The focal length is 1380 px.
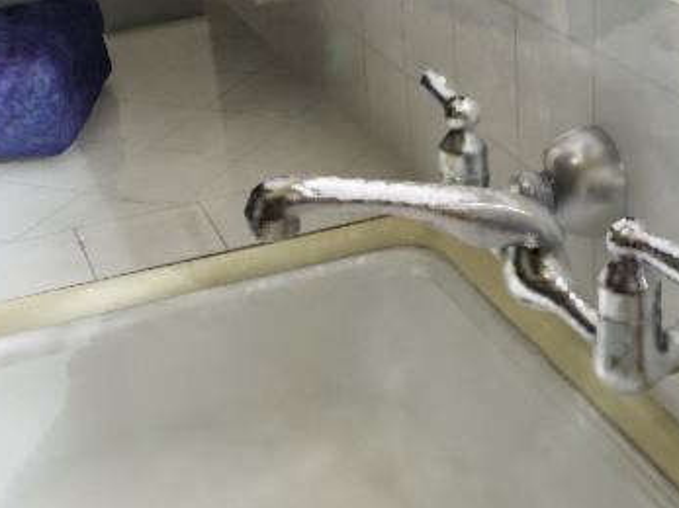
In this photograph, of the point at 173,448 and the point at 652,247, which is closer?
the point at 652,247

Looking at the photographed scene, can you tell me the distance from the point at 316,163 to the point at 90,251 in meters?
0.235

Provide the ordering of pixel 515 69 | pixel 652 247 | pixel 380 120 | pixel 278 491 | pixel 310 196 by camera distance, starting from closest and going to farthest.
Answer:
pixel 652 247
pixel 310 196
pixel 515 69
pixel 278 491
pixel 380 120

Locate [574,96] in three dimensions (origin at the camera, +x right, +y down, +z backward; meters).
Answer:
(0.146, -0.098, -0.873)

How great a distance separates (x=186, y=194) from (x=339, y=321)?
196mm

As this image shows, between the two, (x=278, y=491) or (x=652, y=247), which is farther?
(x=278, y=491)

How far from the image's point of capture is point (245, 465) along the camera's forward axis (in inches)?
44.17

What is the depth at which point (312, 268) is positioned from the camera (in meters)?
1.107

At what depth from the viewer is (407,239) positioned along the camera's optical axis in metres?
1.126

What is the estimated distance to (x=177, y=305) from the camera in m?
1.076

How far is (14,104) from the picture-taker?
4.206ft

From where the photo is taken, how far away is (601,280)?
0.644 m

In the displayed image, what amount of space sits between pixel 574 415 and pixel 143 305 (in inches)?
14.06

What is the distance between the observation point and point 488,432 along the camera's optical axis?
998mm

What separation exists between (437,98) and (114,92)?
28.25 inches

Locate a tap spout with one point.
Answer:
(280, 215)

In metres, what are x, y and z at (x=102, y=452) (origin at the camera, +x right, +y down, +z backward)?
(-0.189, 0.159, -1.093)

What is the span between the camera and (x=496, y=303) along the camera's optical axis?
3.338 ft

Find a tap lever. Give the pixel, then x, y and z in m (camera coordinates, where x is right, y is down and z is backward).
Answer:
(625, 233), at (0.129, -0.009, -0.630)
